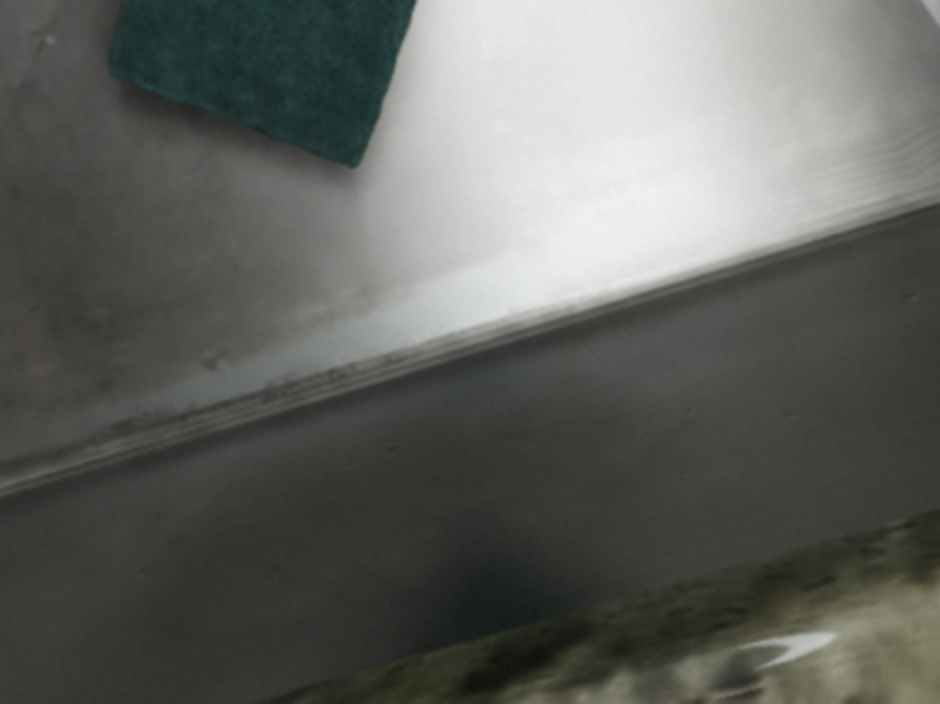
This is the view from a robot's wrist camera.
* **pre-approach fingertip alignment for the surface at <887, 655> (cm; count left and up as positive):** [-6.4, -3.7]
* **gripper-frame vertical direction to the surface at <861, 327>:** down
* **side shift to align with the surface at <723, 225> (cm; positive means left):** -9.5
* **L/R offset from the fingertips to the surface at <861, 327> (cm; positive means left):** -10.4
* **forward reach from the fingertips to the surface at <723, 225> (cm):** 18.9
